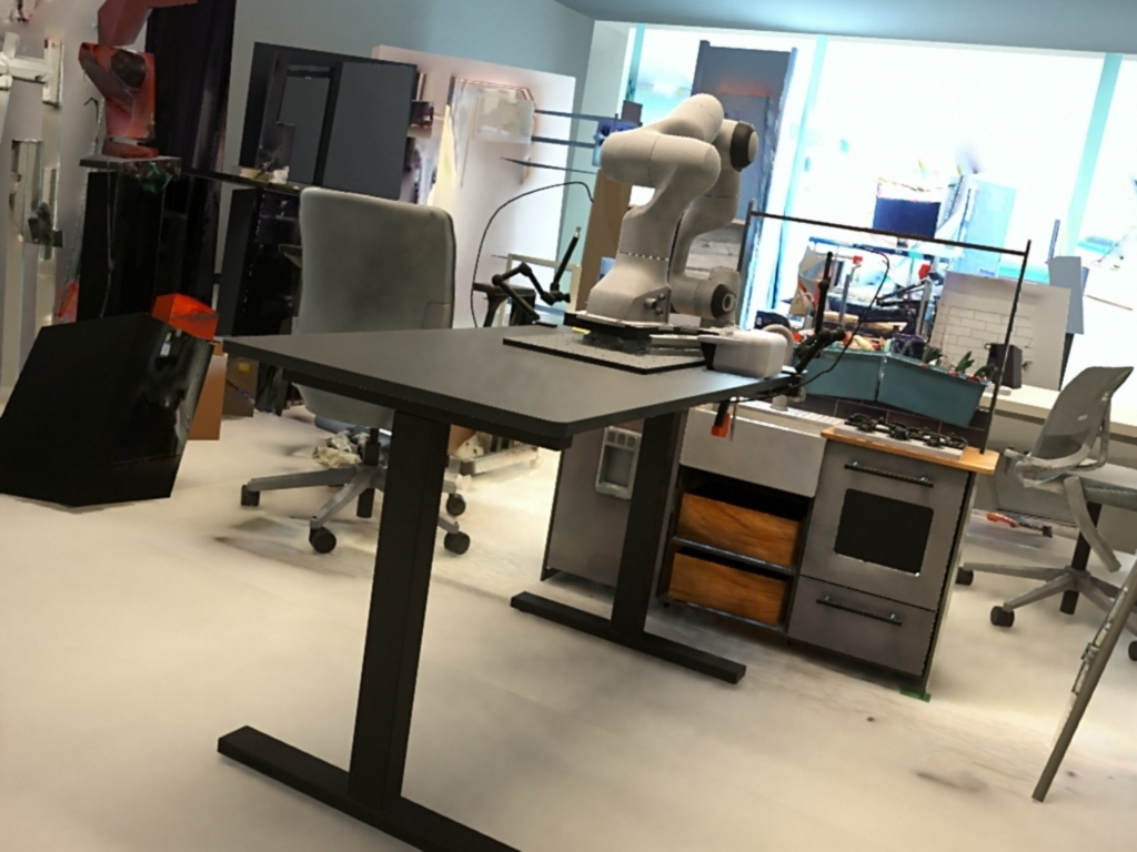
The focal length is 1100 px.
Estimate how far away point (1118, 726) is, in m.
2.669
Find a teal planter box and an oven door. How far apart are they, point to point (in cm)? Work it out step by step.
Teal planter box: pixel (898, 377), depth ≈ 280.5 cm
Oven door: pixel (875, 515), depth ≈ 265.1 cm
Difference across the image ≈ 35.3 cm
Depth difference = 280.5 − 265.1 = 15.4 cm
Straight-line distance = √(difference across the image² + depth difference²) = √(35.3² + 15.4²) = 38.5 cm
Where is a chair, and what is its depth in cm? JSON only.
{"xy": [1084, 477], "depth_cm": 320.2}
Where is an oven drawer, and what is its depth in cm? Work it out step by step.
Location: (834, 625)
Edges: (794, 606), (929, 643)
Size in the image = √((929 − 794)² + (643 − 606)²) = 140 px
Actual size ≈ 32.9 cm
Distance = focal length × actual size ÷ size in the image = 1100 × 32.9 ÷ 140 = 258.5 cm
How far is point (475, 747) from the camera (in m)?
2.066
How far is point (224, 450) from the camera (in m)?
3.865
